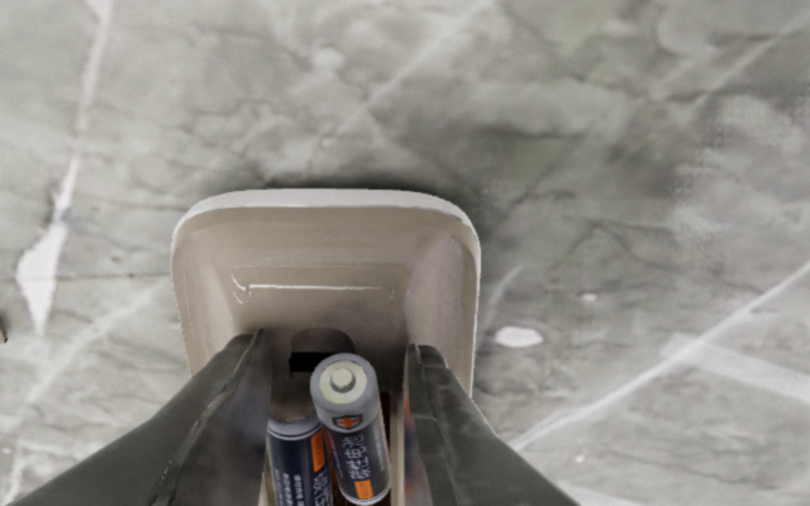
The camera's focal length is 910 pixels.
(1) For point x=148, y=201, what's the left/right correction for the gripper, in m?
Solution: Left: 0.032m.
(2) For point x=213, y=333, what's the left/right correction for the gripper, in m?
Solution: Left: 0.020m.
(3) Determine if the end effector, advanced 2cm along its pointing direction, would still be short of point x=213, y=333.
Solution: No.
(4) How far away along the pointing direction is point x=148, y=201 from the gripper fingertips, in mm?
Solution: 26mm.
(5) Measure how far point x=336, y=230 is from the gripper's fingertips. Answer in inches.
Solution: 0.6in.
